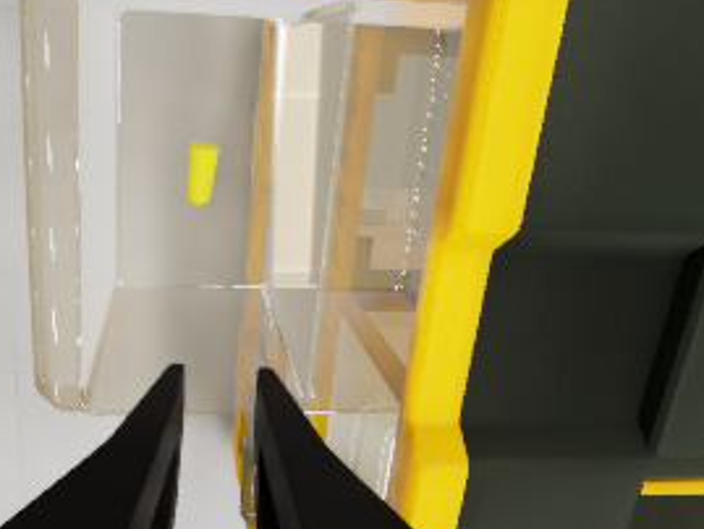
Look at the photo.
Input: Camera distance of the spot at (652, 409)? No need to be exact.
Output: Approx. 7 in
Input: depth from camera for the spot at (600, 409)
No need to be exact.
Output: Approx. 7 in
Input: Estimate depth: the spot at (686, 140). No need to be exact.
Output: Approx. 6 in
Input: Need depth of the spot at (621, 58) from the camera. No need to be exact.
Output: Approx. 5 in
